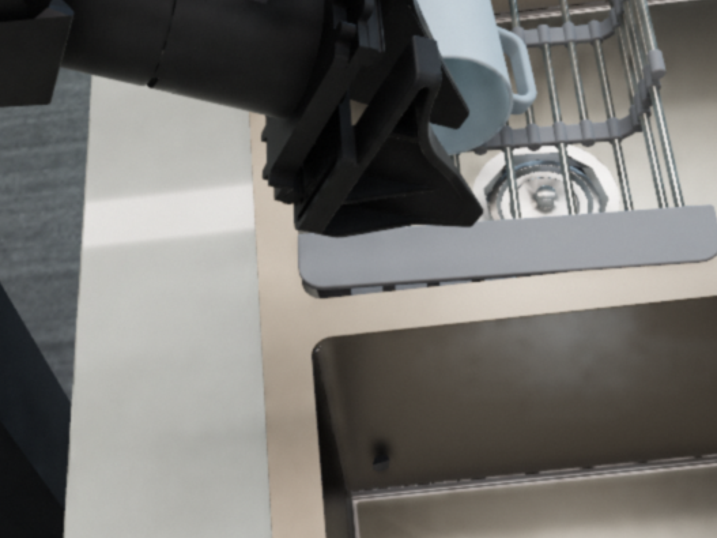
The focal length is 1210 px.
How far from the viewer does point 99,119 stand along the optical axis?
0.726m

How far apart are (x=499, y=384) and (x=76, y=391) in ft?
0.780

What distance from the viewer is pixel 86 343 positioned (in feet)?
2.103

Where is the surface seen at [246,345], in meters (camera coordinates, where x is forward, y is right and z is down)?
(0.635, -0.059, 0.040)

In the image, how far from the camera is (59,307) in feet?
5.270

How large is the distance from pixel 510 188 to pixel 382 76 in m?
0.245

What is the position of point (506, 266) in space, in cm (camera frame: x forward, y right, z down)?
(64.7, 7.9, -0.1)

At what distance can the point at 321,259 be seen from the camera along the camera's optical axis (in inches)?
25.86

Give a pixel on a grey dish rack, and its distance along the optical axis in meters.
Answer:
[504,254], 0.652 meters

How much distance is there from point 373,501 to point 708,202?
341 mm

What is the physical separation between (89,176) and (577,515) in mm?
376

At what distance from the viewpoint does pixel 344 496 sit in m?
0.791

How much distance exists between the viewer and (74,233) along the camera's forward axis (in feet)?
5.482

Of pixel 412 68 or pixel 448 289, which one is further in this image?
pixel 448 289

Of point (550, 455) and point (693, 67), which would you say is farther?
point (693, 67)

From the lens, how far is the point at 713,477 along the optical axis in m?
0.791

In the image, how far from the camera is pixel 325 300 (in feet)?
2.114

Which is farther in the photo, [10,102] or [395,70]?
[395,70]
